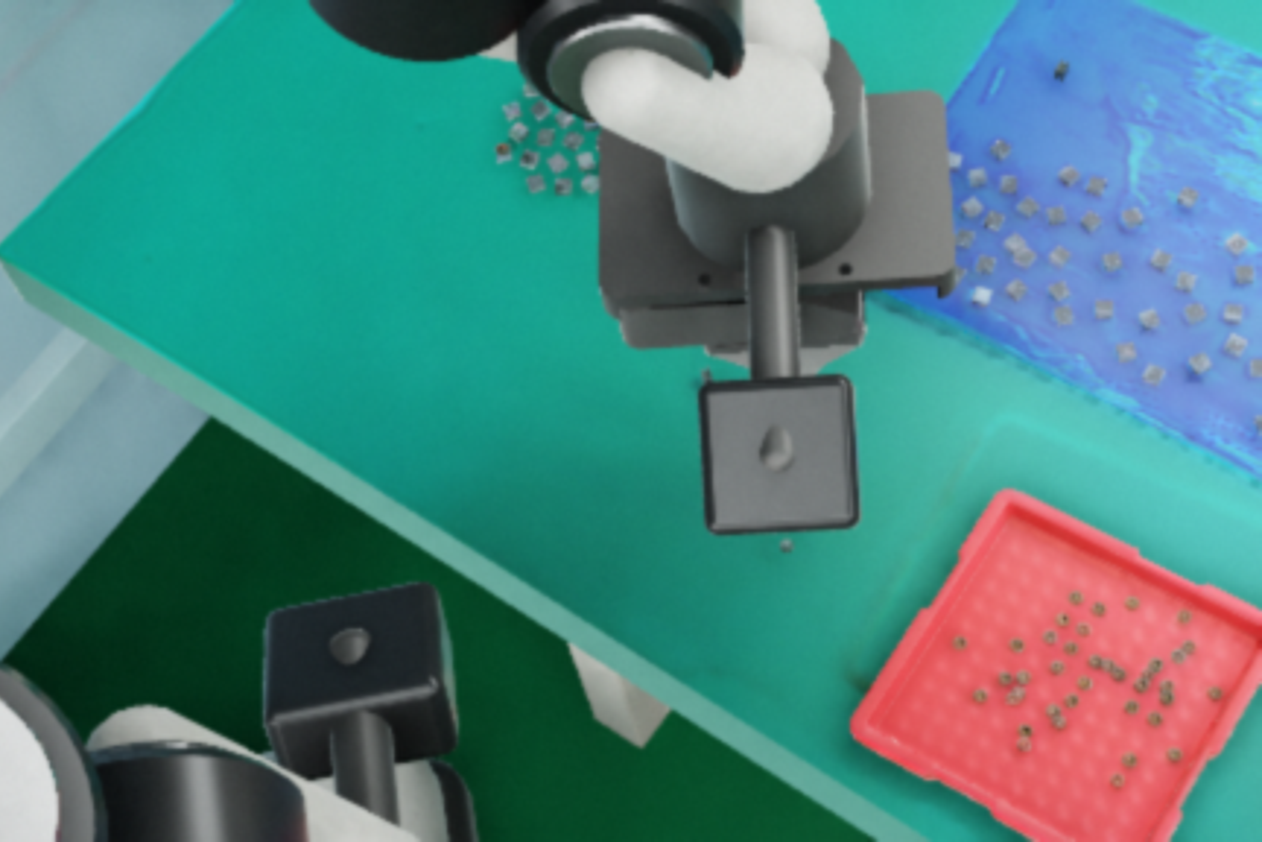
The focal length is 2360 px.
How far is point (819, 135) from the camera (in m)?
0.625
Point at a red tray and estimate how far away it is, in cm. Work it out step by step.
Location: (1020, 568)
Endpoints: (932, 605), (1208, 760)
Size in pixels = √((1208 − 932)² + (760 − 605)²) = 317 px
Physical size ≈ 9.6 cm
Distance from the camera = focal length × physical size / size in pixels = 2360 × 9.6 / 317 = 71.5 cm
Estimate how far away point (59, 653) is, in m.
1.665
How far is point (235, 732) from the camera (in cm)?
161.2
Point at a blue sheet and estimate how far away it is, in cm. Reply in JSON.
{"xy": [1169, 124], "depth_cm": 83.6}
